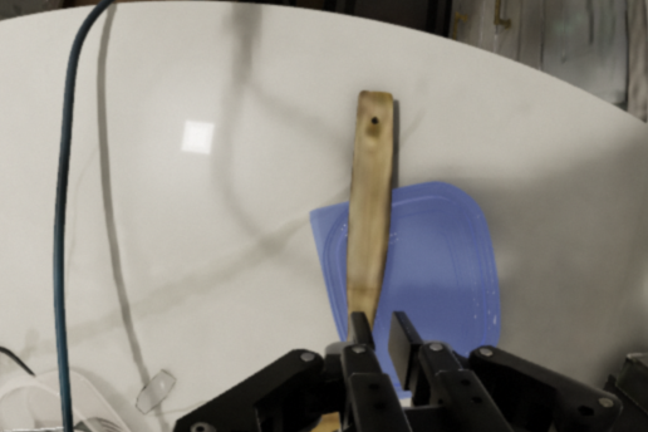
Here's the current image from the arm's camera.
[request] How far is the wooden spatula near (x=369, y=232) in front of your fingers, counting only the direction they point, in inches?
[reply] 3 inches
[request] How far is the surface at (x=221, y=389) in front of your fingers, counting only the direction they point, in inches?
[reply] 4 inches
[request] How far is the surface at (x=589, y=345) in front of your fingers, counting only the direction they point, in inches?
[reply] 3 inches
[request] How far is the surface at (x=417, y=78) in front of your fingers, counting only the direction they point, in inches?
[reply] 3 inches
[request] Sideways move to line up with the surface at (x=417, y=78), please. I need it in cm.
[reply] right: 4 centimeters
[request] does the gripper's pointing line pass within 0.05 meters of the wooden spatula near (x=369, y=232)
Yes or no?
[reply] yes
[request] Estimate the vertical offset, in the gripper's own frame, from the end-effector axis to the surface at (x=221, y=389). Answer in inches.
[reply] down: 4 inches
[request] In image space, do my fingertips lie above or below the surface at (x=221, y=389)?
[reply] above
